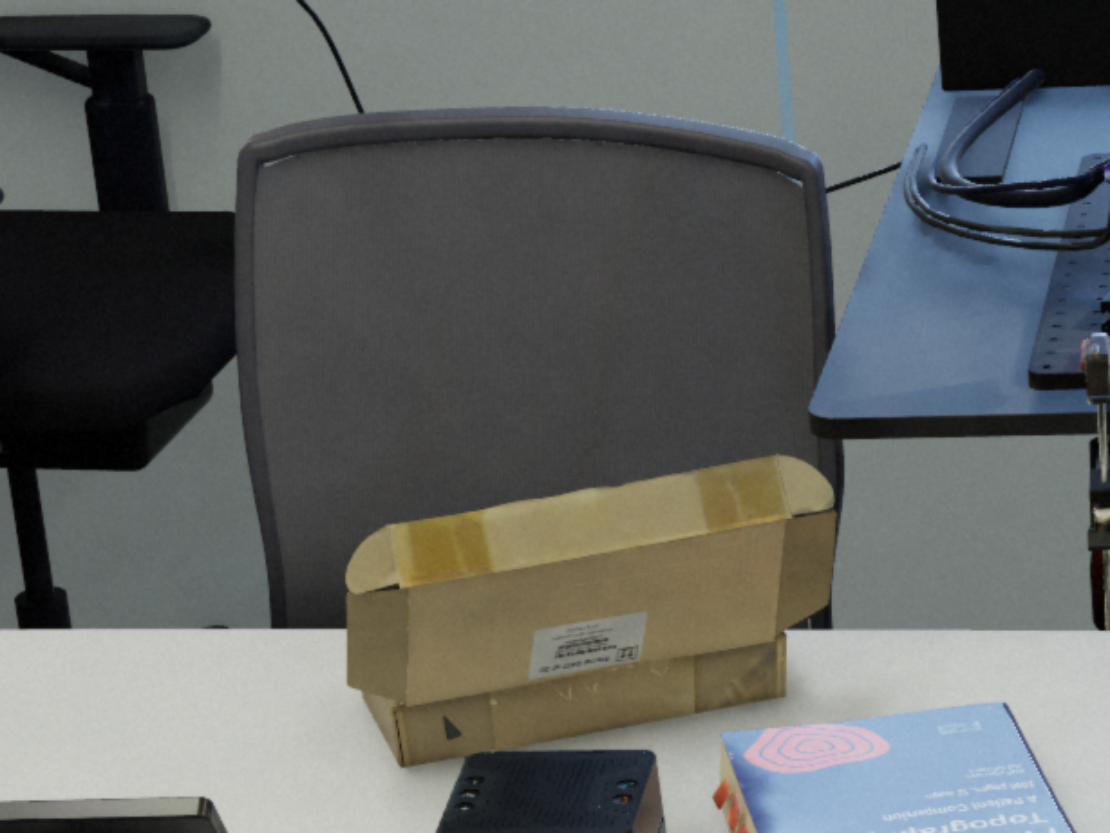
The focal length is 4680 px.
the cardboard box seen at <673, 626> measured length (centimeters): 32
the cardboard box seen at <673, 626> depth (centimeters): 298
